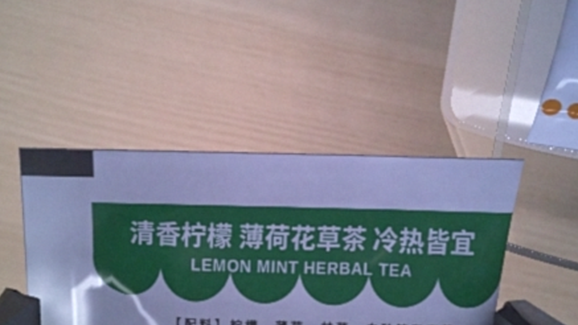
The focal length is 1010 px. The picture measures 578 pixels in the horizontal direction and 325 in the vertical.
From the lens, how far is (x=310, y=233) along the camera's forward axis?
0.140 meters

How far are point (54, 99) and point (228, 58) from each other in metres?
0.056

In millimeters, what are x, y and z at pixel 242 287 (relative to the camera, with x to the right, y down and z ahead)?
(-6, 17, 140)

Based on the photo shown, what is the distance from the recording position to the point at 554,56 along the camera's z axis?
224 mm

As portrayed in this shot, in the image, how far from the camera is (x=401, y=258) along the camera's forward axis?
0.461ft

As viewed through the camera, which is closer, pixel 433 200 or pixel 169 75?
pixel 433 200

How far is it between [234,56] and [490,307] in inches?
7.38

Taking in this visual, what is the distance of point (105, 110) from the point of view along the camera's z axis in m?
0.318

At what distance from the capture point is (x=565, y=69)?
0.732 ft

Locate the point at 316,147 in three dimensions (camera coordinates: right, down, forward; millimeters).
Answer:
(9, -5, 321)

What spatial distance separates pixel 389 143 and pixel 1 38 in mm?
126

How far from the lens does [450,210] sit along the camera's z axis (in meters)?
0.141

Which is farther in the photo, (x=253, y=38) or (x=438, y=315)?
(x=253, y=38)

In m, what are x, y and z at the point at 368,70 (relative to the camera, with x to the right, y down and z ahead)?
(0.025, -0.029, 0.318)

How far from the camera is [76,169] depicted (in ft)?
0.451

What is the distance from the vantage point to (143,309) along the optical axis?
0.463 feet

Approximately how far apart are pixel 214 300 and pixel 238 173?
18 millimetres

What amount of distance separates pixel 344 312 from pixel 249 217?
0.019 meters

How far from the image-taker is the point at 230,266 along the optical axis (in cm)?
14.0

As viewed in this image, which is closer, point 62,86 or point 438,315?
point 438,315
